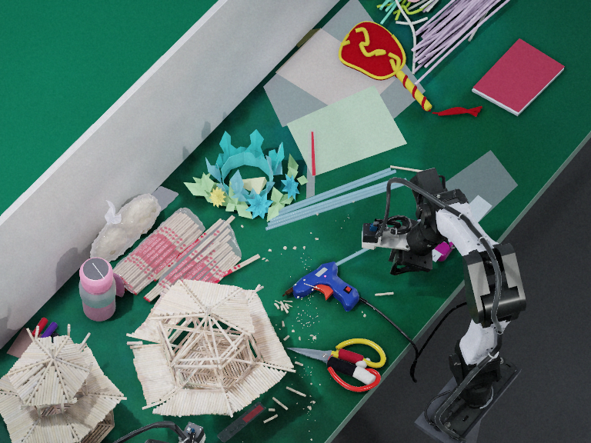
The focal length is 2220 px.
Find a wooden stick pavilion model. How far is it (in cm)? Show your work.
Pixel: (155, 382)
Edges: (134, 365), (274, 332)
Apparent size = √((274 - 134)² + (365 - 332)²) = 144 px
Real size ≈ 27.3 cm
Distance = focal length · real size / apparent size = 2220 · 27.3 / 144 = 420.9 cm
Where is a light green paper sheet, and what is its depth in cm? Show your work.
Pixel: (370, 118)
Edges: (301, 153), (390, 114)
Apparent size = √((390 - 301)² + (153 - 114)²) = 97 px
Real size ≈ 21.3 cm
Distance = focal length · real size / apparent size = 2220 · 21.3 / 97 = 487.5 cm
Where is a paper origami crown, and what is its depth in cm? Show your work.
Pixel: (236, 194)
Edges: (229, 211), (261, 149)
Apparent size = √((261 - 229)² + (211 - 149)²) = 70 px
Real size ≈ 14.5 cm
Distance = focal length · real size / apparent size = 2220 · 14.5 / 70 = 459.9 cm
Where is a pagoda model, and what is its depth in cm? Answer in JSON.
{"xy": [90, 408], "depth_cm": 410.6}
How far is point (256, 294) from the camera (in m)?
4.242
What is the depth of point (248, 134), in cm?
459.3
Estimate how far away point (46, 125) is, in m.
4.593
